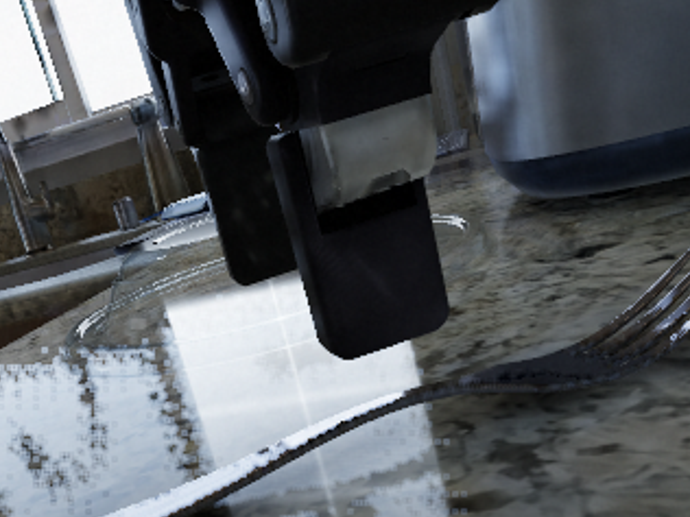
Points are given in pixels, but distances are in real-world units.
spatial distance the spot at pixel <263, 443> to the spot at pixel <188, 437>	2.8 centimeters.
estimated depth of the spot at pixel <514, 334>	20.9 centimeters.
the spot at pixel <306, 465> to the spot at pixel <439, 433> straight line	3.1 centimeters.
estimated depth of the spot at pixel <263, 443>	17.0 centimeters.
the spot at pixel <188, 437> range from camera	18.5 centimeters.
